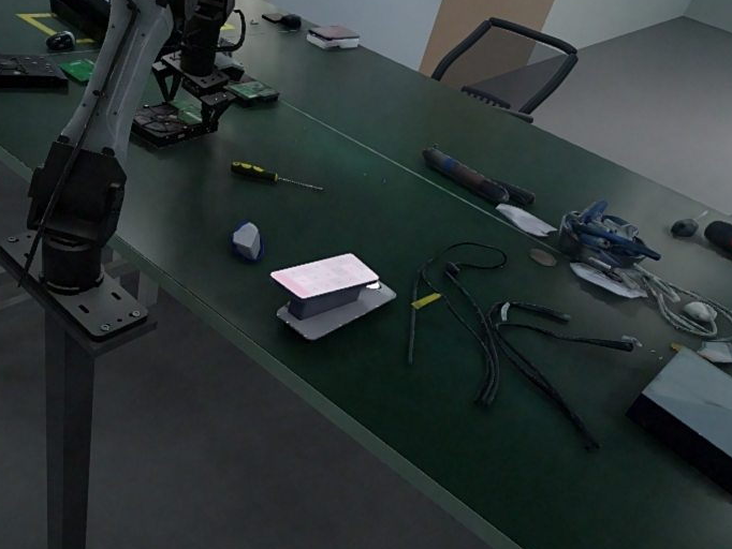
Query: How far away from the viewer does pixel column 112, row 119 sit?
A) 642 mm
B) 230 mm
C) 138 mm
D) 384 mm
Result: A)
Query: Please report the distance between the lens and the hard drive at column 156, row 130.
A) 2238 mm
B) 3315 mm
C) 1511 mm
D) 1020 mm
Result: D)
Query: Give me the range from the camera to pixel column 129, row 365.
A) 2396 mm
B) 1609 mm
Result: B)
Query: Camera-to-grey metal case at column 726, row 409 range?
A) 818 mm
B) 1421 mm
Result: A)
Query: Can you tell how far pixel column 223, row 475 is from the camera?
A) 1436 mm
B) 658 mm
Result: A)
Query: camera to pixel column 253, row 73 distance pls
A) 337 mm
B) 697 mm
C) 1440 mm
D) 163 mm
Result: C)
Query: Find the depth of pixel column 637, row 484.
A) 726 mm
B) 1376 mm
Result: A)
Query: Need depth of pixel column 659, row 417 from the camera.
A) 219 mm
B) 1491 mm
C) 787 mm
D) 415 mm
Result: C)
